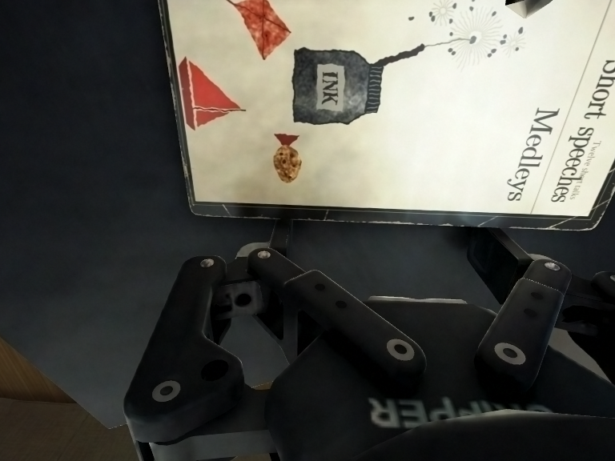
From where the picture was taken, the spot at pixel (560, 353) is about 0.083m away.
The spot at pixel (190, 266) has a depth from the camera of 0.108m.
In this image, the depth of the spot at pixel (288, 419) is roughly 0.066m.
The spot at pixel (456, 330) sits 0.088m from the camera.
